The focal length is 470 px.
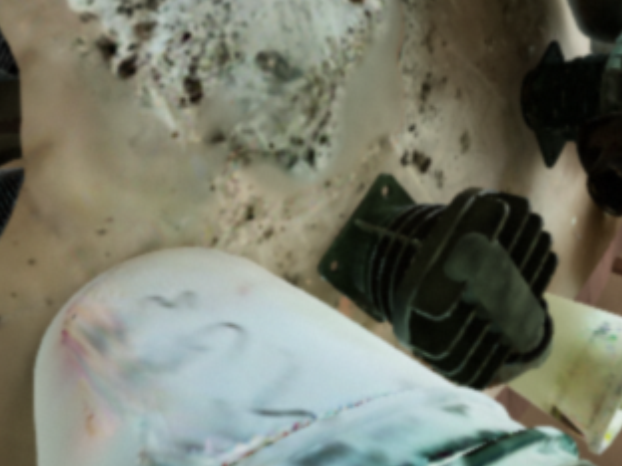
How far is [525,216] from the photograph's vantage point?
222 mm

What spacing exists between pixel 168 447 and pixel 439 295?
140 millimetres

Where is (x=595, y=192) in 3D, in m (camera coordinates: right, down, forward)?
(0.205, -0.021, 0.300)

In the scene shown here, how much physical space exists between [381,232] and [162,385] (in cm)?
16.7

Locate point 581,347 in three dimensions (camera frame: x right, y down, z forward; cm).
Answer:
(19.0, 8.2, 29.0)

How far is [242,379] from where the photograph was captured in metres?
0.132

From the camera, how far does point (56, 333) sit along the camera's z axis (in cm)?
21.0

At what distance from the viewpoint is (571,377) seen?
28.7 centimetres

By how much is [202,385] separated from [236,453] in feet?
0.108

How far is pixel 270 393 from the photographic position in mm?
124

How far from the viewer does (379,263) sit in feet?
0.901

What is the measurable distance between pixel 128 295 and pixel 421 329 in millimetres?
141

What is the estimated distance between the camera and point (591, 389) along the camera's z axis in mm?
273

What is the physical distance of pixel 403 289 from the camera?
229 millimetres

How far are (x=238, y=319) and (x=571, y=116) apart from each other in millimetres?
331

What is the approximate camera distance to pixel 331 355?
14.5 cm

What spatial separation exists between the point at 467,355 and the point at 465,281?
0.041 m

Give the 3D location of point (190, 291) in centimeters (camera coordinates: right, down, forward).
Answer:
(-4.9, 2.5, 19.3)
